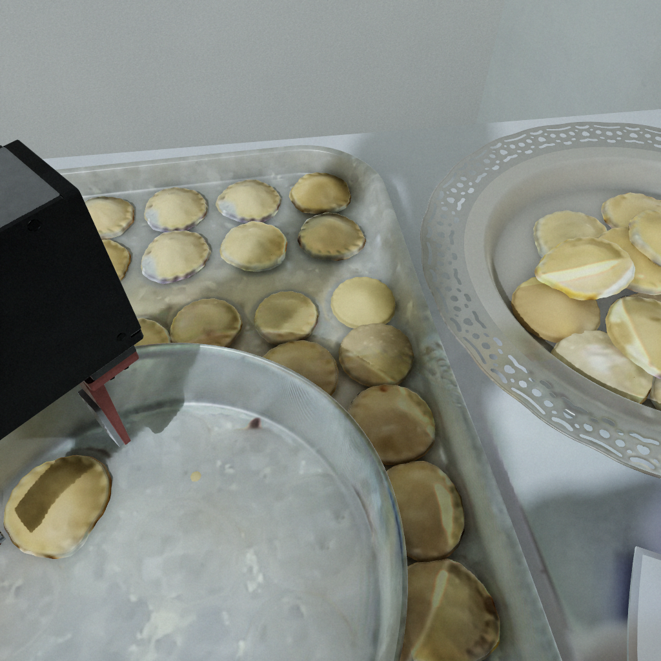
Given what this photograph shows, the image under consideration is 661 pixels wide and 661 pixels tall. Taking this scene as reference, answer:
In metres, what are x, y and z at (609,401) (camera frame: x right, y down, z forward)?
(0.136, 0.035, 0.283)

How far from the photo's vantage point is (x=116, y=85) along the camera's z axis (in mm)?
1459

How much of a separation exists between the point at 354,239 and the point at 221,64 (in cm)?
118.2

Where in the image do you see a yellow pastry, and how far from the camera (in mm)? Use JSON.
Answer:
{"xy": [64, 485], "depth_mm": 327}

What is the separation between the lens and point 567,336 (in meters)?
0.328

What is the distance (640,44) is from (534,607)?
1.025 meters

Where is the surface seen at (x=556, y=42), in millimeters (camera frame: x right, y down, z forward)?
(484, -617, 1237)

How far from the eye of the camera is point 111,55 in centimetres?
139.9

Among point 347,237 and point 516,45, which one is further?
point 516,45

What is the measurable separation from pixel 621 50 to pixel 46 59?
4.128 feet

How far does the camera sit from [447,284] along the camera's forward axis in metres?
0.328

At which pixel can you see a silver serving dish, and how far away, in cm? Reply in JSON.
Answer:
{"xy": [618, 168], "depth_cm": 41.2}

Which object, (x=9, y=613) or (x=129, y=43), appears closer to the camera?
(x=9, y=613)

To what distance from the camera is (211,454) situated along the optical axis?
34.8 centimetres

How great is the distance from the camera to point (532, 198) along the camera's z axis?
405 millimetres

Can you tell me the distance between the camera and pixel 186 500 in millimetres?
332

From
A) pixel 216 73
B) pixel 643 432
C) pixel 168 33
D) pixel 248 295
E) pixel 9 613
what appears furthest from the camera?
pixel 216 73

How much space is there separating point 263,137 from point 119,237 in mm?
1242

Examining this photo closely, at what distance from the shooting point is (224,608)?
29.9cm
